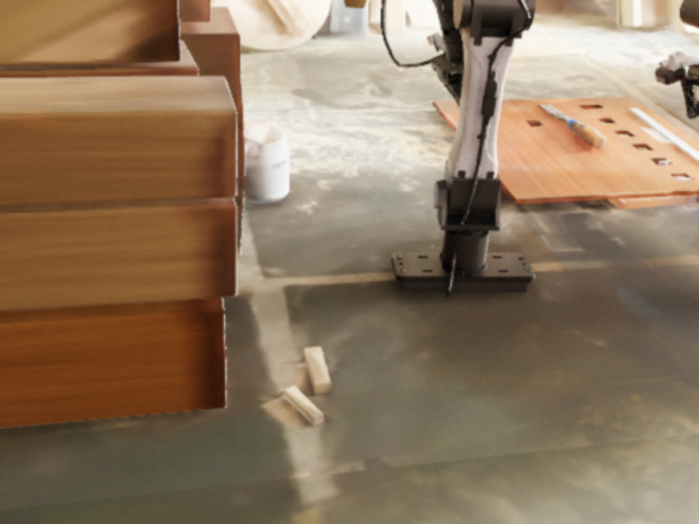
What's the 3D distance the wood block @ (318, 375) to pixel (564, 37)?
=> ~178.1 centimetres.
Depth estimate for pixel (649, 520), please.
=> ~89.2 centimetres.
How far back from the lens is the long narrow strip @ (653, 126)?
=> ~181.9 centimetres.
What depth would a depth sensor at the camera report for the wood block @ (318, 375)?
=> ~104.7 centimetres.
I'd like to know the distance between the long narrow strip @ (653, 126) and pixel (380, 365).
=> ~101.3 centimetres.
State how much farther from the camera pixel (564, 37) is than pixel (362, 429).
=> ~152.6 centimetres.
